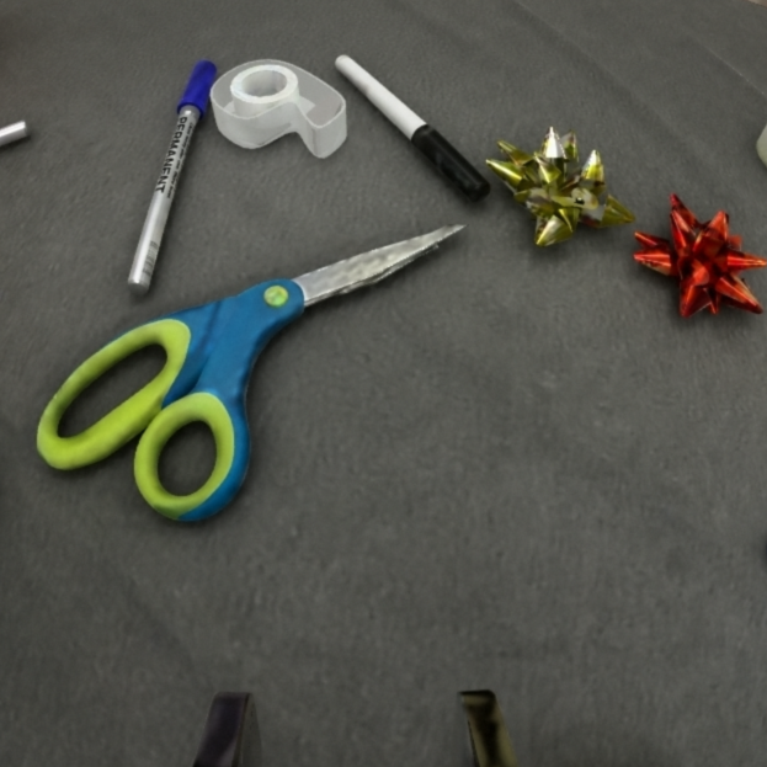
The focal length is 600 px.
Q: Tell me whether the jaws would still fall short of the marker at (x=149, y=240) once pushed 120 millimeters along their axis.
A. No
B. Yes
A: B.
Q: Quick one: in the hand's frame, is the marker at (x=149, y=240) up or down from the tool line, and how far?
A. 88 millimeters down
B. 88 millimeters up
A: B.
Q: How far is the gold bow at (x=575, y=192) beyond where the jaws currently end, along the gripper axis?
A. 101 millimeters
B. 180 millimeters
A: B.
